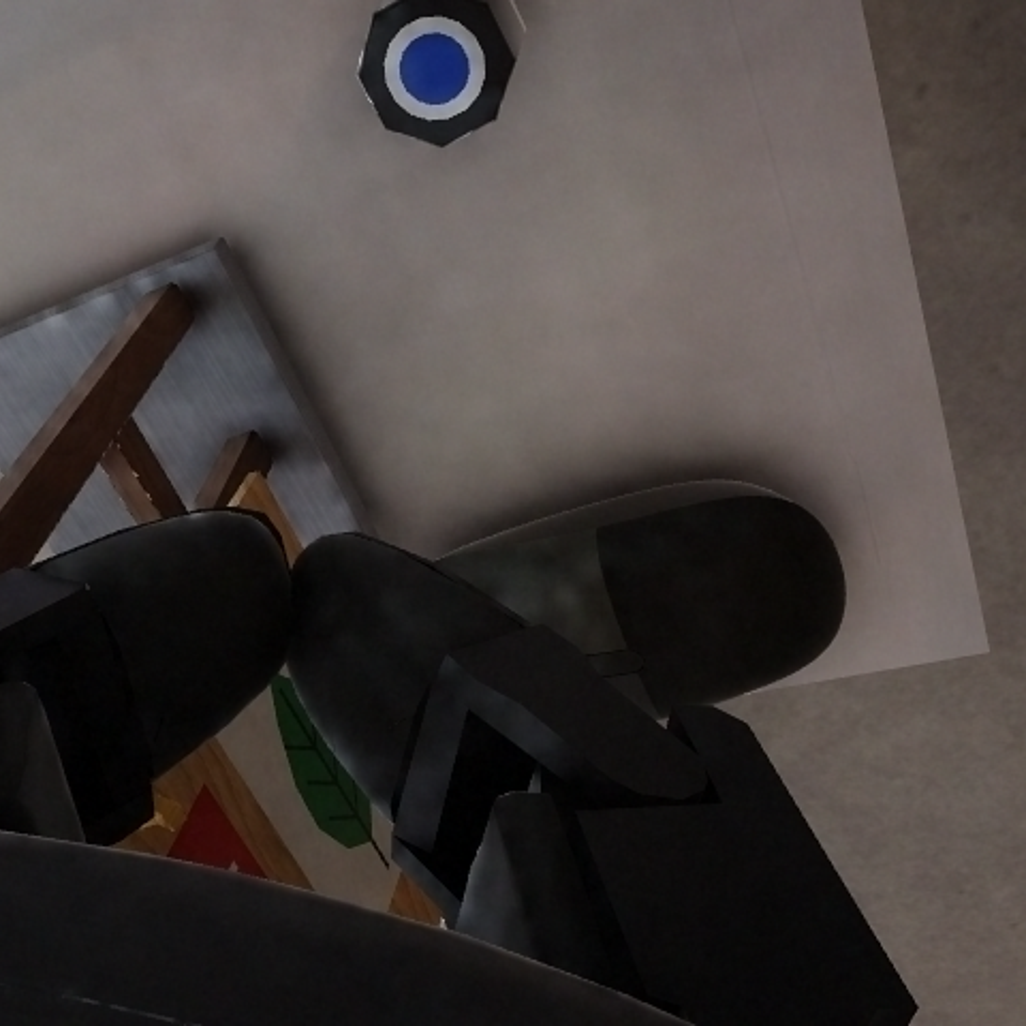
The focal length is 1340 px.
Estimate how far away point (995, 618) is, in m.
1.200
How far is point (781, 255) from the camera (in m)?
0.324
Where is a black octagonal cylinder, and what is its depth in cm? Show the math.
Location: (464, 82)
Edge pixels: (357, 73), (512, 73)
Size in pixels = 512 − 357 = 155 px
Actual size ≈ 3.1 cm
Distance = focal length × actual size / size in pixels = 1340 × 3.1 / 155 = 26.8 cm
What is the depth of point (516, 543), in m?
0.359
